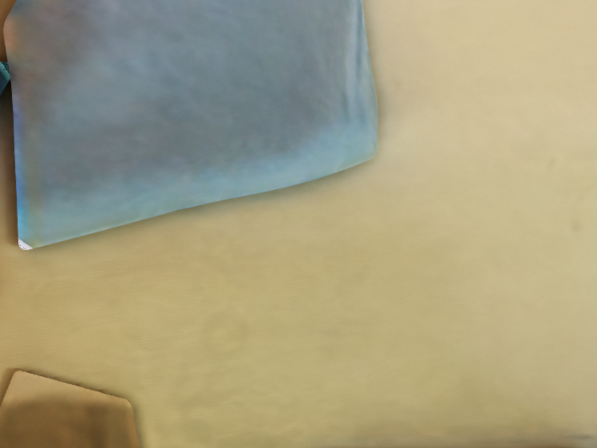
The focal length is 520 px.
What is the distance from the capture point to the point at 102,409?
32.1 cm

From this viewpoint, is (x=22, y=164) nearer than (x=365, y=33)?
Yes

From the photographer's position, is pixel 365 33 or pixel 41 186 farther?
pixel 365 33

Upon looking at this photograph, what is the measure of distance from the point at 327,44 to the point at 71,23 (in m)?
0.174

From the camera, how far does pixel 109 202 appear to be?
0.346 metres

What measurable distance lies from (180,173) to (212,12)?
10.6cm

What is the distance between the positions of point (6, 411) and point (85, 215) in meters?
0.135

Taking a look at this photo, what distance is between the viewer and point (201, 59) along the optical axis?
13.46 inches

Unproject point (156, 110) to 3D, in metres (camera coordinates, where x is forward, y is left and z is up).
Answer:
(0.343, 0.093, 0.074)

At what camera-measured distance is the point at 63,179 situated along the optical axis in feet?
1.146

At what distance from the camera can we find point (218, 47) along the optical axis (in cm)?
34.3

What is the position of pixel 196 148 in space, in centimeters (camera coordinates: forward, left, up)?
(34.2, 6.7, 4.9)

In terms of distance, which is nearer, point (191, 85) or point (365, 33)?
point (191, 85)

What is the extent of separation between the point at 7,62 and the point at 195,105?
148 millimetres

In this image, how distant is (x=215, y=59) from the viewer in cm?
34.2

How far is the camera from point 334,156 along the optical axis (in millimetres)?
350

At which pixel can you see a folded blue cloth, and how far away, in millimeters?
(237, 30), 345 millimeters

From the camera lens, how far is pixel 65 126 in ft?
1.164
